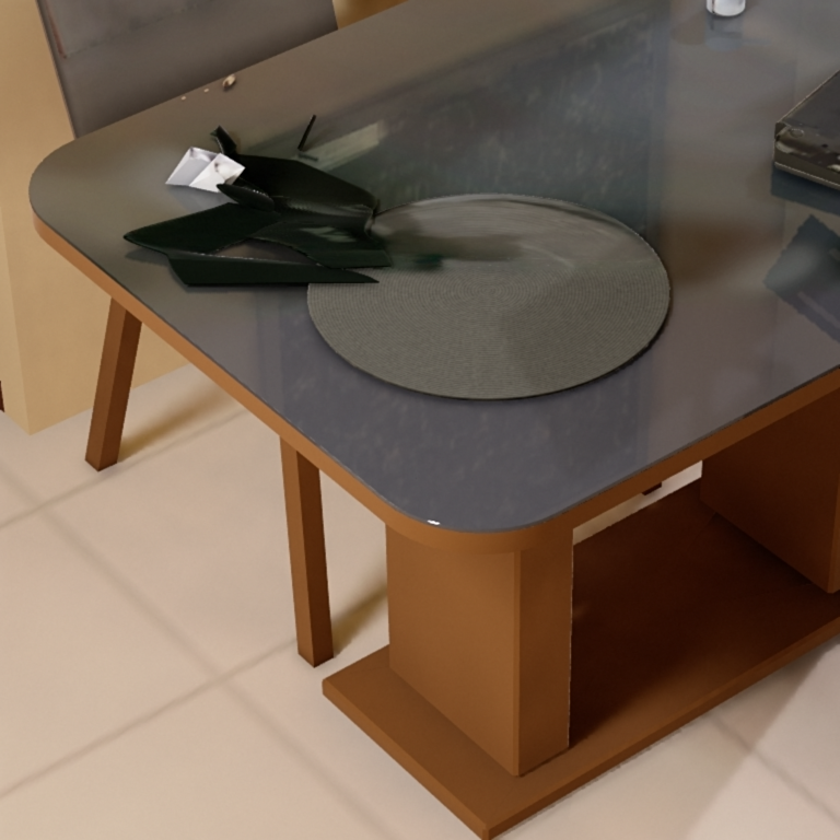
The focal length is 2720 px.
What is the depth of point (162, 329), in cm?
288.2
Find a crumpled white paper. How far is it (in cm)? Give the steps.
Location: (199, 172)
Edge pixels: (178, 164), (238, 175)
Apparent size = √((238 - 178)² + (175 - 164)²) = 61 px
Real size ≈ 7.2 cm
Distance = focal length · real size / apparent size = 2720 · 7.2 / 61 = 321.0 cm
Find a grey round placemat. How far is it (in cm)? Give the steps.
Location: (474, 278)
Edge pixels: (307, 297), (669, 297)
Apparent size = 669 - 307 = 362 px
Real size ≈ 38.3 cm
Distance = focal length · real size / apparent size = 2720 · 38.3 / 362 = 287.8 cm
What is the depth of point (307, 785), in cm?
339.3
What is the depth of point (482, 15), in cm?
336.2
